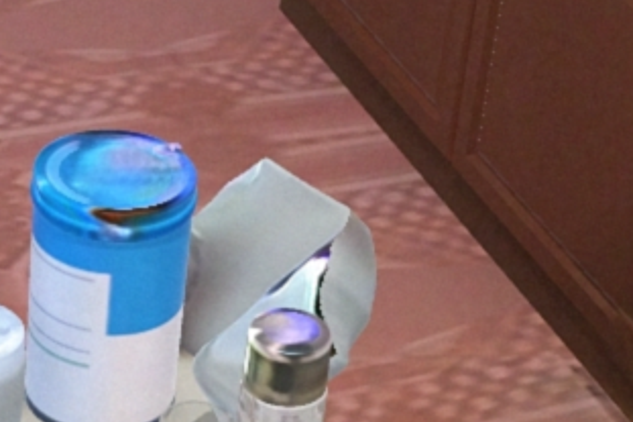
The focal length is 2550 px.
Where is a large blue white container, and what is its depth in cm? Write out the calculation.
Position in the image: (117, 390)
Opposite edges: (28, 320), (181, 332)
Span in the image = sqrt((181 - 28)**2 + (332 - 320)**2) = 153 px
True span ~ 12.5 cm
Distance from the camera = focal length * true span / span in the image = 2550 * 12.5 / 153 = 208.3 cm
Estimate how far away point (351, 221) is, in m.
2.10
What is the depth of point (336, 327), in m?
2.04
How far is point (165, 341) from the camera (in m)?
2.09
